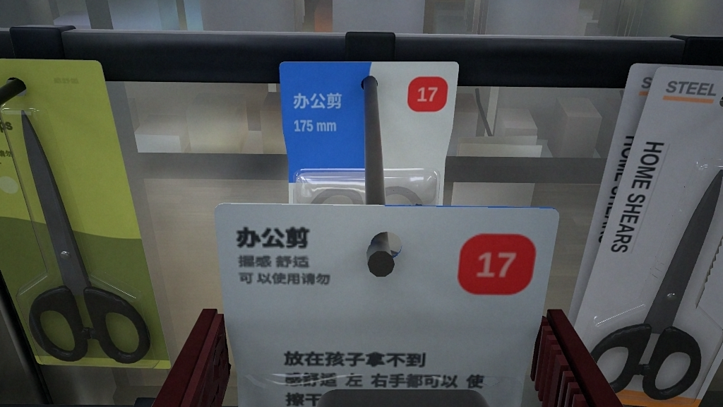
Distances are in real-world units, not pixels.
**Question:** Please estimate how far the spot at pixel (640, 82) lies from the spot at pixel (270, 345).
**Answer:** It comes to 8 inches.

**Question:** Tell me the distance from the viewpoint to the spot at pixel (245, 204).
**Answer:** Approximately 6 inches.

**Question:** Can you tell how far the spot at pixel (285, 340) is from the camera?
**Answer:** Somewhere near 6 inches.

**Question:** What depth would a depth sensor at the camera report for the spot at pixel (442, 309)?
**Answer:** It's about 6 inches away.

**Question:** Say which is more distant from the camera: the spot at pixel (640, 82) or the spot at pixel (270, 345).
**Answer:** I'd go with the spot at pixel (640, 82).

**Question:** Checking: how far is the spot at pixel (219, 232) from the spot at pixel (281, 66)?
**Answer:** That's roughly 6 inches.

**Question:** the depth at the spot at pixel (219, 232)?
**Answer:** Looks like 6 inches.

